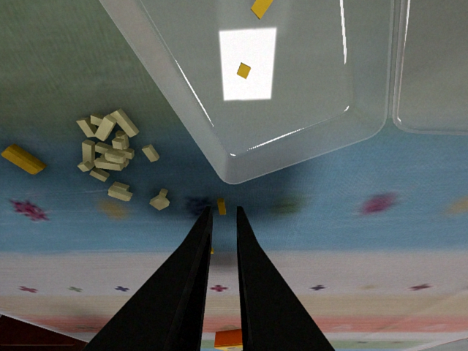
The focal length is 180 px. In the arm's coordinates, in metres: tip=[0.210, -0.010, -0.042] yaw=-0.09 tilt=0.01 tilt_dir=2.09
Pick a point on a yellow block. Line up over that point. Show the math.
Yellow block: at (9, 154)
Where the gripper would land: (225, 199)
Gap right in the picture ~ -0.109 m
Gap up in the picture ~ 0.037 m
Picture right, in the arm's axes = (cos(yaw), sin(yaw)) = (cos(-0.09), sin(-0.09)) = (0.996, -0.090)
Picture up, in the arm's axes = (-sin(yaw), cos(yaw)) = (0.090, 0.996)
Move = gap right * picture right + gap up * picture up = -0.109 * (0.996, -0.090) + 0.037 * (0.090, 0.996) = (-0.105, 0.047) m
New position = tip + move = (0.210, -0.010) + (-0.105, 0.047) = (0.105, 0.037) m
Distance to move = sqrt((-0.105)**2 + 0.047**2) = 0.115 m
Lined up before moving (within 0.02 m)? 0.115 >= 0.02, so no
